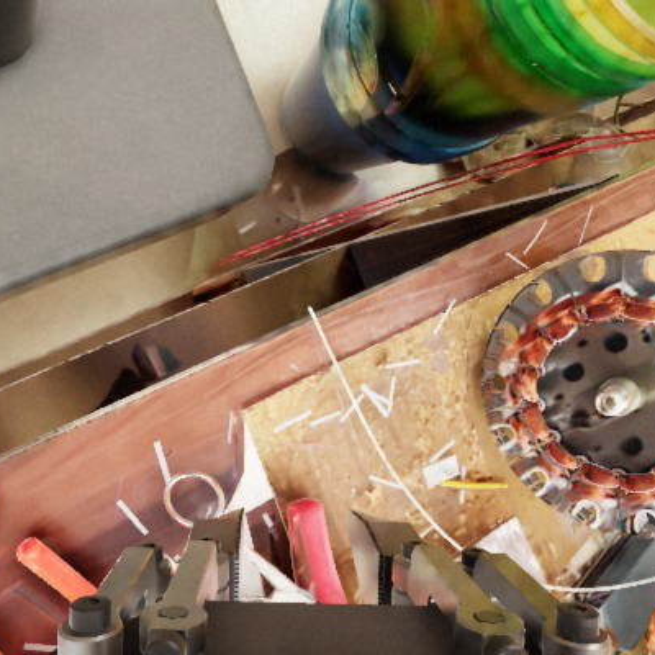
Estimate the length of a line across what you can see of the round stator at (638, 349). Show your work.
True span ~ 13.2 cm
Edge pixels: (638, 248), (638, 536)
Apparent span = 536 - 248 = 288 px
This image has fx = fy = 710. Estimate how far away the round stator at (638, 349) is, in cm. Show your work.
Distance from the camera = focal length * true span / apparent span = 710 * 13.2 / 288 = 32.5 cm
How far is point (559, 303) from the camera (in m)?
0.338
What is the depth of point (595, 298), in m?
0.328
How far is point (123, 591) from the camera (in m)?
0.124
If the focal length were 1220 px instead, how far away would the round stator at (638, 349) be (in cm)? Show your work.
Distance from the camera = focal length * true span / apparent span = 1220 * 13.2 / 288 = 55.9 cm
